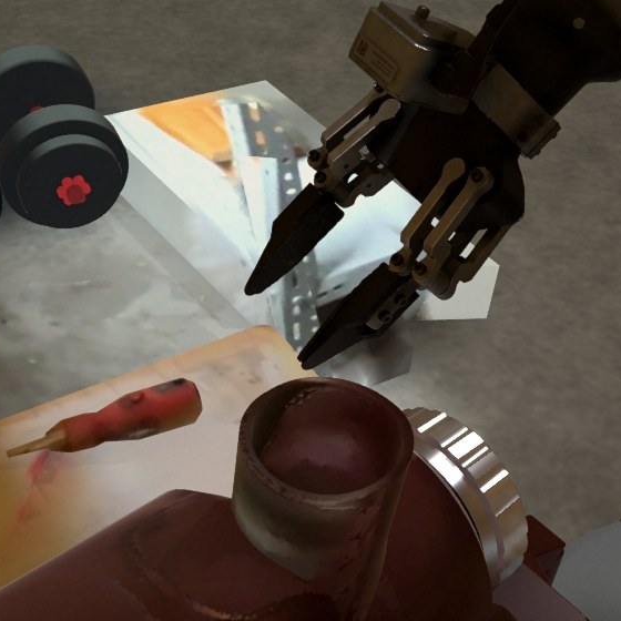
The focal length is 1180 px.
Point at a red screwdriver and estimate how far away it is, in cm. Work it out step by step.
Location: (81, 434)
Edge pixels: (6, 454), (200, 396)
Apparent span = √((200 - 6)² + (454 - 396)²) = 202 px
True span ≈ 9.2 cm
Depth = focal length · true span / apparent span = 1180 · 9.2 / 202 = 53.7 cm
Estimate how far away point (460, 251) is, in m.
0.526
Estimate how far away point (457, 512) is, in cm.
30.8
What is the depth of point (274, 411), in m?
0.282
